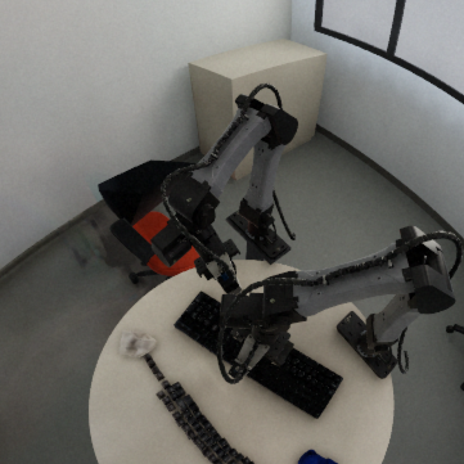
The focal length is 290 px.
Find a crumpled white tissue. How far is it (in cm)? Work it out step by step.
Location: (135, 347)
Edge pixels: (120, 341), (154, 347)
Span in the image = sqrt((154 - 120)^2 + (347 - 341)^2) = 35 px
Actual span: about 9.0 cm
Distance from the camera = focal length * actual span / span in the image = 290 * 9.0 / 35 = 74.6 cm
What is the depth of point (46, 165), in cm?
153.1
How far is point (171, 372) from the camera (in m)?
0.701
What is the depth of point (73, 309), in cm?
164.9
